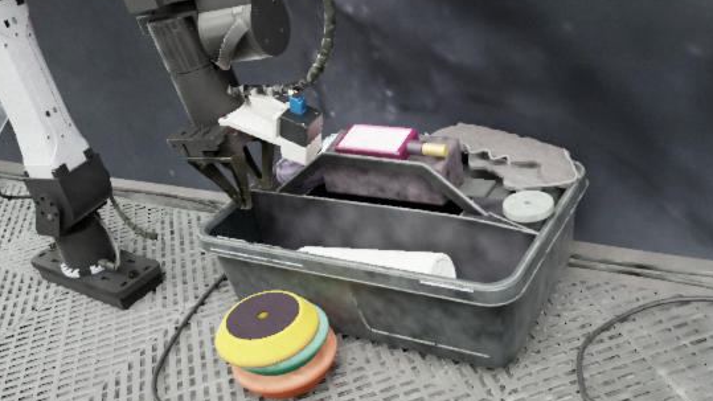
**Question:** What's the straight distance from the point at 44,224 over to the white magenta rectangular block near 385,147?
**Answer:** approximately 432 mm

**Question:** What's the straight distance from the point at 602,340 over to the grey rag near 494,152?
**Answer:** approximately 221 mm

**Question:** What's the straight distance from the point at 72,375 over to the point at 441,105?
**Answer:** approximately 512 mm

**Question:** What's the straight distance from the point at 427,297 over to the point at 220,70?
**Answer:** approximately 284 mm

